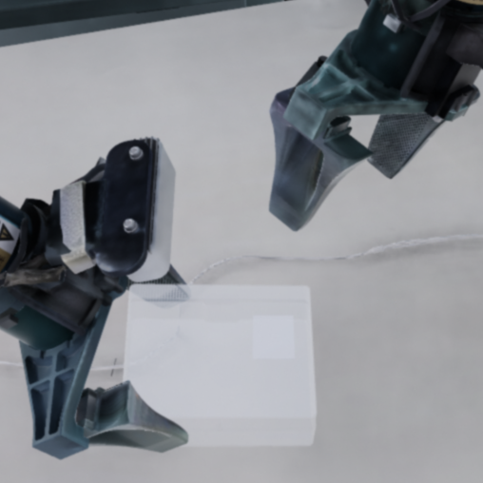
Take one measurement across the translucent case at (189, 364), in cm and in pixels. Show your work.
Actual size ≈ 10.8 cm
Endpoints: (123, 364), (314, 366)
Size in pixels = √((314 - 123)² + (366 - 364)²) = 191 px
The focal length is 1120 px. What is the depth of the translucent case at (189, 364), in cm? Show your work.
Distance from the camera = focal length × actual size / size in pixels = 1120 × 10.8 / 191 = 63.3 cm
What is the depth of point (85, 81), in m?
0.878
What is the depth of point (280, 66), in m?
0.886
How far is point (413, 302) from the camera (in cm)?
74.6
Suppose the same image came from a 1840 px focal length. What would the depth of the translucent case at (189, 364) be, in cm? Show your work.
Distance from the camera = focal length × actual size / size in pixels = 1840 × 10.8 / 191 = 104.0 cm
